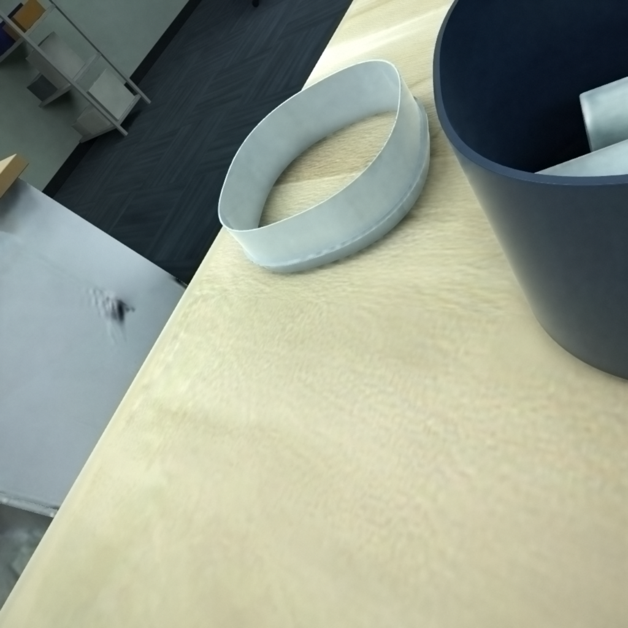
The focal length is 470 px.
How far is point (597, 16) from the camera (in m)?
0.18
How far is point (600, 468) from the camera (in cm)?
14.6
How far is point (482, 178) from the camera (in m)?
0.11
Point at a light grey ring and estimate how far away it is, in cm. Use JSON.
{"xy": [259, 162], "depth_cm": 34.3}
